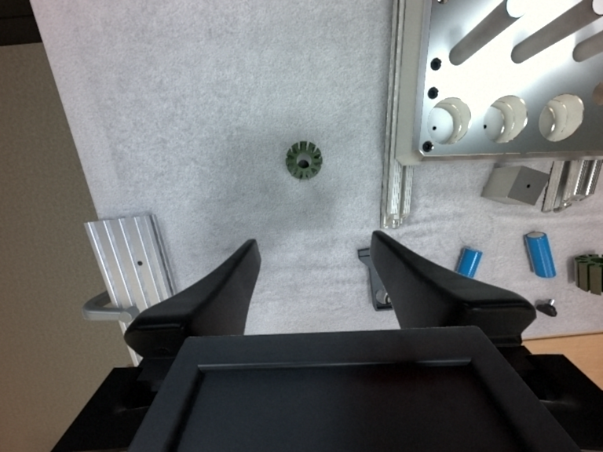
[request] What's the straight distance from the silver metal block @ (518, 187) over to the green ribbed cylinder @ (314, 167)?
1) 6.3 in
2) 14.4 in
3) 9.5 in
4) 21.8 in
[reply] 3)
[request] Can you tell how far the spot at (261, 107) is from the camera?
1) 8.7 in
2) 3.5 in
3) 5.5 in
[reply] 1)
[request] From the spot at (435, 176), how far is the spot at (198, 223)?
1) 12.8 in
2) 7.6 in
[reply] 1)
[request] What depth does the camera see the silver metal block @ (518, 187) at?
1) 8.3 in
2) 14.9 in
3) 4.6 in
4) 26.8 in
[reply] 1)
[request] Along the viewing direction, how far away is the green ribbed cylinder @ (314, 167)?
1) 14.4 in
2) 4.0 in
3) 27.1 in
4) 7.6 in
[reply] 4)
